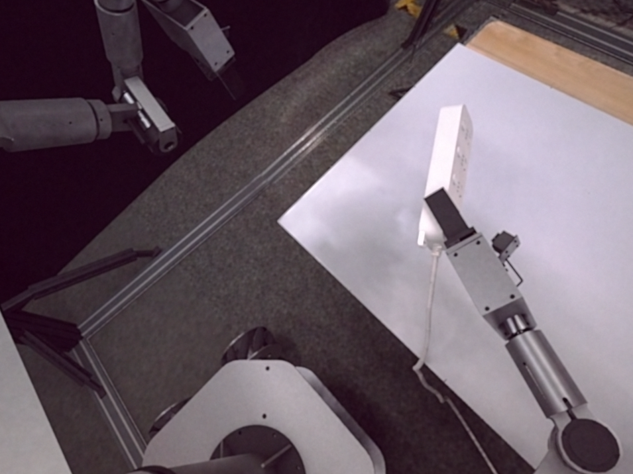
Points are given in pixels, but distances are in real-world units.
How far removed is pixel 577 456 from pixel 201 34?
0.68 m

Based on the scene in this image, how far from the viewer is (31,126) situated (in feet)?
1.84

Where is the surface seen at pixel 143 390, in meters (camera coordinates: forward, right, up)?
(1.456, -0.607, -0.541)

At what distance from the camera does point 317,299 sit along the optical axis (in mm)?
1404

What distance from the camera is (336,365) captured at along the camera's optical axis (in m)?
1.30

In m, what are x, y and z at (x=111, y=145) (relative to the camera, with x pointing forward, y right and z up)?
(1.645, -0.811, 0.362)

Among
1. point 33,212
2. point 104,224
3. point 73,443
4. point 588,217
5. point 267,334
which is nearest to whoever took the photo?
point 588,217

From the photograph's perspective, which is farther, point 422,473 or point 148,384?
point 148,384

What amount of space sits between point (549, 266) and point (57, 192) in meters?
1.70

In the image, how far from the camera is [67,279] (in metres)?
1.42

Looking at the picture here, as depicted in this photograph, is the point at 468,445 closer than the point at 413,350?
No

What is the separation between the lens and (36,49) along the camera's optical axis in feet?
4.29

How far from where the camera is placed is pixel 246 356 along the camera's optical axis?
120.1 centimetres

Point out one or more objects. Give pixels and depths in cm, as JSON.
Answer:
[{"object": "white power cord", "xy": [429, 308], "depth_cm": 56.0}, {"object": "white power strip", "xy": [455, 136], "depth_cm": 56.6}]

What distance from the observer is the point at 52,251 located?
5.680 feet

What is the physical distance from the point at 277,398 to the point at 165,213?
1030 millimetres

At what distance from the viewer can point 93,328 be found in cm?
159.4

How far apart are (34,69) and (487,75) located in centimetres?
136.6
